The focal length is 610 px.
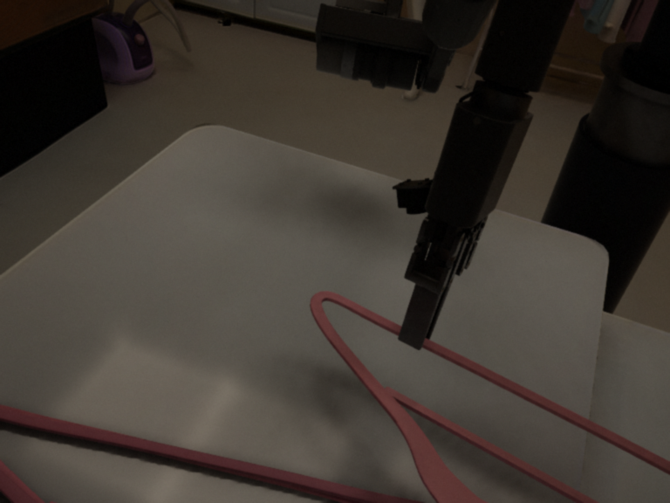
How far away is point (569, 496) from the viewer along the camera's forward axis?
433mm

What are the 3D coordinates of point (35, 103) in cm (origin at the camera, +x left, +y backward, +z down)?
(100.7, -206.2, -49.7)

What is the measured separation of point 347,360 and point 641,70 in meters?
0.625

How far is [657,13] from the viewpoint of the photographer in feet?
2.701

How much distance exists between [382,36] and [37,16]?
5.529ft

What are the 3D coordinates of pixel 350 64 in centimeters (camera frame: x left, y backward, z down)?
(-1.7, -68.5, -20.9)

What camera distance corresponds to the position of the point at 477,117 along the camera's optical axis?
1.350 feet

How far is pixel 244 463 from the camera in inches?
19.47

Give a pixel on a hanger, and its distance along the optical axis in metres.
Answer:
[434,469], 0.437 metres

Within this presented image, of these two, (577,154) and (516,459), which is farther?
(577,154)

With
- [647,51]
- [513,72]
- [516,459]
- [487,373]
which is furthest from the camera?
[647,51]

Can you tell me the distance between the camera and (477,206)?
0.439 metres

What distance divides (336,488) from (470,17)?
0.408 meters

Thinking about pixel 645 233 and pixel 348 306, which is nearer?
pixel 348 306

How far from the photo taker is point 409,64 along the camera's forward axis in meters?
0.675

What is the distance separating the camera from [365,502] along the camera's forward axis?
48.1 centimetres

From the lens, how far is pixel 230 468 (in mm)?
491
